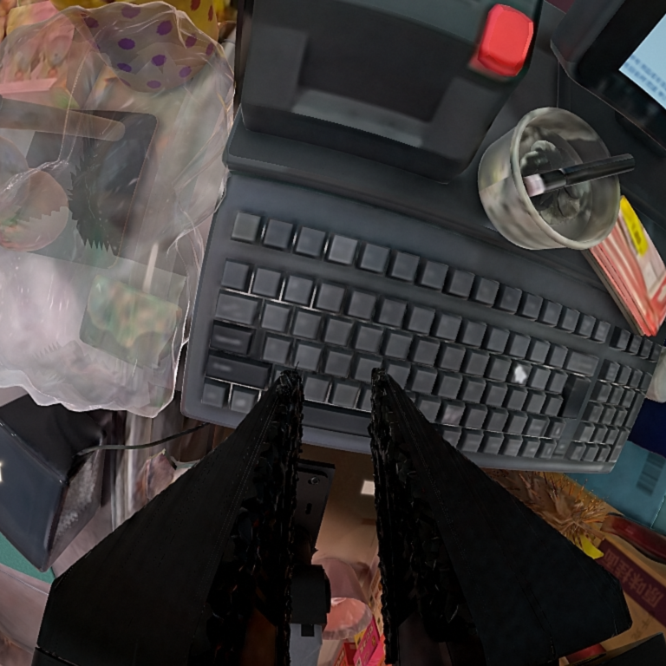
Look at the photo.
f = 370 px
required lateral move for the spot at pixel (439, 53): right
end effector to the clear plastic bag at pixel (69, 200) axial (inches): 3.3
the clear plastic bag at pixel (69, 200) left-right offset from the jaws (inches; count right as positive): -5.2
the spot at pixel (513, 458) horizontal side vs hand: right
